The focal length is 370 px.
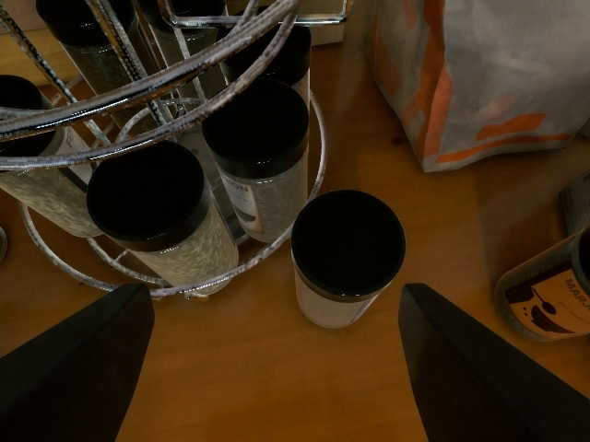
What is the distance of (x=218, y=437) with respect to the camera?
0.642 ft

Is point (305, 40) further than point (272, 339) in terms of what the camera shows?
No

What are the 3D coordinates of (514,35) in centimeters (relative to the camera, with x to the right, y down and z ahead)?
(10.4, -8.8, 17.6)

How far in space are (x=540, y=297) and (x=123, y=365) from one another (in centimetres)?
18.6

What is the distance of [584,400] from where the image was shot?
0.143 feet

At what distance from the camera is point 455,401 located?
54 millimetres

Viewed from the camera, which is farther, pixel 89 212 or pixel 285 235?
pixel 285 235

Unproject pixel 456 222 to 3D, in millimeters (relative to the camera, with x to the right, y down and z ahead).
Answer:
(106, 1, 243)

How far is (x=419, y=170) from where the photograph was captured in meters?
0.259

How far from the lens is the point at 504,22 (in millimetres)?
170

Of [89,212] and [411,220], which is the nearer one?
[89,212]

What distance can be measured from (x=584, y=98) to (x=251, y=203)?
20.1cm

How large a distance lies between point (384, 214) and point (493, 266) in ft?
0.408

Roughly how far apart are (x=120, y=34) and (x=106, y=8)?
0.045ft

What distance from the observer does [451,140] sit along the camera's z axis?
23.6cm

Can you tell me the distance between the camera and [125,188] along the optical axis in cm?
14.0

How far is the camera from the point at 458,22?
0.171 m
